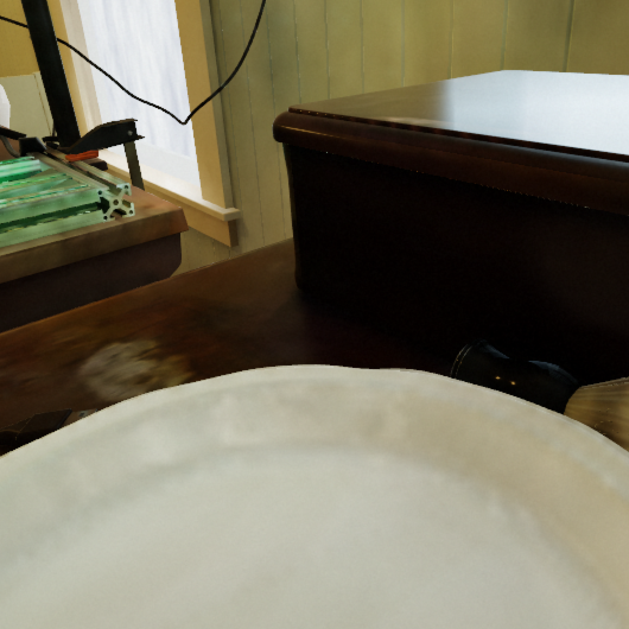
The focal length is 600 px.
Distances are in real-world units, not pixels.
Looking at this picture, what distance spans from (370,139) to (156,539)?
20.0cm

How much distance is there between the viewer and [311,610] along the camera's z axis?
0.169 meters

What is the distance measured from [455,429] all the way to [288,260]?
0.275 meters

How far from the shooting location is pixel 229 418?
23.7 cm

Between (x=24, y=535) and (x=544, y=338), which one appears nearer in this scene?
(x=24, y=535)

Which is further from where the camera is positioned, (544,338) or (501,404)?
(544,338)

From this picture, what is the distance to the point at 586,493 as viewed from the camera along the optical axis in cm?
17.6

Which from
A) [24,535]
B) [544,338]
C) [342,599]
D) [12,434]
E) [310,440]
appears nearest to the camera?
[342,599]

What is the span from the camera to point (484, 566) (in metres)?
0.175

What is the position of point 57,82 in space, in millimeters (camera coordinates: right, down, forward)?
(-348, -317, 840)

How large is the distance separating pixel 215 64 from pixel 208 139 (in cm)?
15.4

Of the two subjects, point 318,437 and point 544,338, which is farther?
point 544,338

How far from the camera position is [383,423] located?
227mm

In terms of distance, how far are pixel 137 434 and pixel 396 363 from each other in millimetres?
143

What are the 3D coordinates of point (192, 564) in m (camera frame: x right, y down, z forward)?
(-0.037, 0.077, 0.189)

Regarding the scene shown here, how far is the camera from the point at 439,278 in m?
0.297

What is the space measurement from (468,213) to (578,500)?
138mm

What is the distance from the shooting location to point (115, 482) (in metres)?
0.221

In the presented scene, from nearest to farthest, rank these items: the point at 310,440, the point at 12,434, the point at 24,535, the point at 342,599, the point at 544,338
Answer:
the point at 342,599, the point at 24,535, the point at 310,440, the point at 544,338, the point at 12,434

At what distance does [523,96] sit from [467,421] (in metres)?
0.222

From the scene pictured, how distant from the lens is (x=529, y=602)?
0.533 feet

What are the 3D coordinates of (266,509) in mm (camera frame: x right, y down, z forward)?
(-16, 66, 206)

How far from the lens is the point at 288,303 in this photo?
0.398 m
